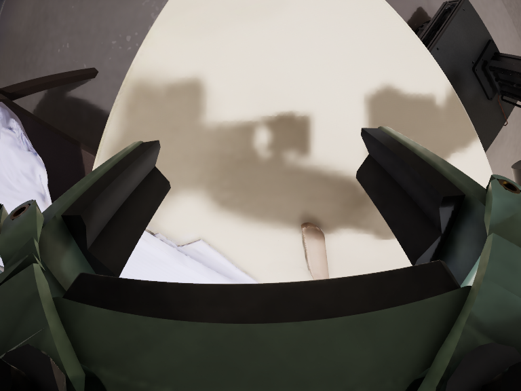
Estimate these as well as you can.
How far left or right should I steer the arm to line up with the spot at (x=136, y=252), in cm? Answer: left 13.9 centimetres
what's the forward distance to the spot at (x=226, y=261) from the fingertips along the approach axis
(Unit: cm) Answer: 8.2 centimetres
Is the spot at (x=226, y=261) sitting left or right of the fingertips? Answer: left
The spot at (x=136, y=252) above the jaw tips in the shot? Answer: no
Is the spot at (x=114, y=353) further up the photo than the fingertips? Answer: no
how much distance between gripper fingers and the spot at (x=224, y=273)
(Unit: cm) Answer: 20.4 centimetres
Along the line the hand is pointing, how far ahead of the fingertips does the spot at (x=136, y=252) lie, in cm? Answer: 6.8 centimetres
